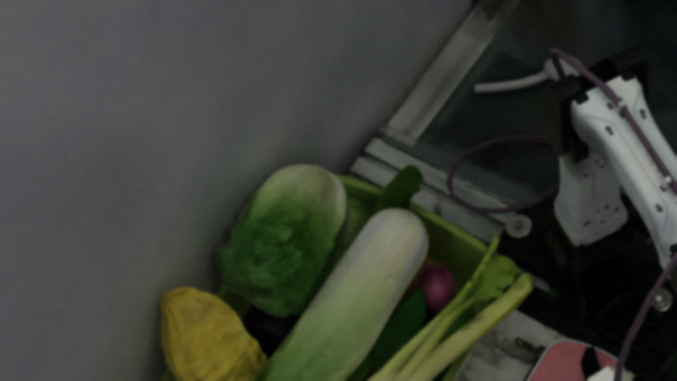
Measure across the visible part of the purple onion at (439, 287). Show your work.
True size ≈ 3.5 cm
Opposite edges: (424, 292), (454, 283)
Size in the image = √((454 − 424)² + (292 − 283)²) = 31 px
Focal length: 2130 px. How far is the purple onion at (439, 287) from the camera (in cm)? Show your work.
Distance from the camera = focal length × true size / size in the image = 2130 × 3.5 / 31 = 240.5 cm
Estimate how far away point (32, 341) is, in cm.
202.6
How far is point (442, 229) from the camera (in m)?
2.31
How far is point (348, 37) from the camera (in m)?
2.34
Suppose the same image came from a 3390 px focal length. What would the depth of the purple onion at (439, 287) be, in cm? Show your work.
Distance from the camera = focal length × true size / size in the image = 3390 × 3.5 / 31 = 382.7 cm
